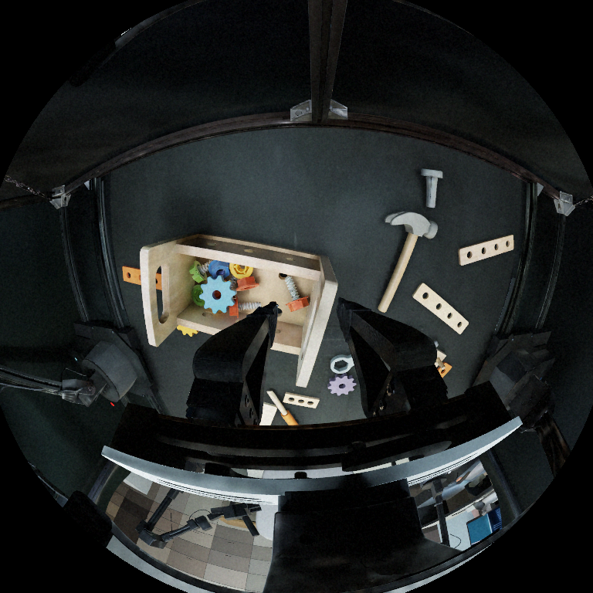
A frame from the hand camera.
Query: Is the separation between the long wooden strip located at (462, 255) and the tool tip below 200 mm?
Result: no
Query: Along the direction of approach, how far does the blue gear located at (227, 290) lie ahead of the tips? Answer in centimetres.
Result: 12.0
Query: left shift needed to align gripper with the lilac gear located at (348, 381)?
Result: no
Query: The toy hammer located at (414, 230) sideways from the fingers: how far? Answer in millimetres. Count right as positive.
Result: 154
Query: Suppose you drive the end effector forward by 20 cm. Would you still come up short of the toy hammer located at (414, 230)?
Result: no
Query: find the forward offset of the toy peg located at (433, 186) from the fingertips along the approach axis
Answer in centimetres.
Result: 15.3
